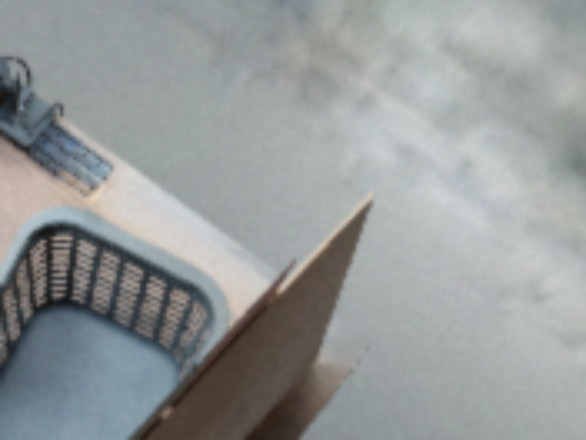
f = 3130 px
Say whether the grey plastic basket seen at (x=54, y=428) is located less than 2m from the camera that shot this. Write 1 for yes and 0 for no.
0
I'd like the distance from the camera to pixel (x=64, y=305). Measure in m.
approximately 4.29m
Can you tell how far pixel (x=278, y=318) is from the camera (m)?
approximately 3.74m
Tell me how far into the scene pixel (x=124, y=331) sits, measured from the camera. Measure in m.
approximately 4.29m
In this photo, does pixel (x=234, y=265) lie less than 2.3m from the point the shot was taken from? Write 1 for yes and 0 for no.
0
What is the distance between the camera and pixel (x=214, y=325) (m)?
approximately 4.06m
